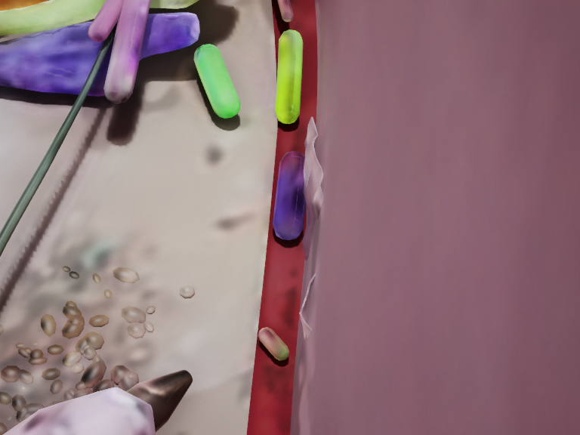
In this image, the depth of the pinkish purple rod @ (126,33) is roughly 13.1 inches.
The camera sees the light green rod @ (215,74) at a depth of 13.5 inches.
The surface at (158,313) is at a depth of 12.2 inches.
The distance between the lens and the surface at (181,5) is 13.6 inches.
In the real scene, the light green rod @ (215,74) and the pinkish purple rod @ (126,33) are separated by 1.1 inches, point to point.
From the viewpoint of this photo, the surface at (140,340) is 12.1 inches away.
